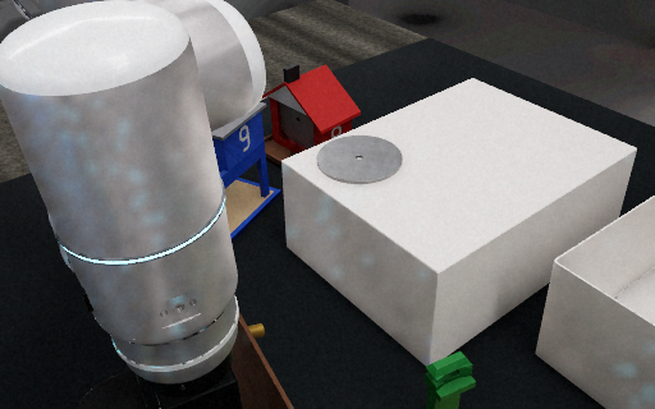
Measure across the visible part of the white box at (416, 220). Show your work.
Physical size ≈ 39.8 cm
Opposite edges: (330, 283), (562, 116)
Size in pixels = sqrt((562 - 330)^2 + (283 - 116)^2) = 286 px
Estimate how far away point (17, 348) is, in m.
0.779
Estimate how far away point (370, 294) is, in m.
0.776
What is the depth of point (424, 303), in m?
0.691
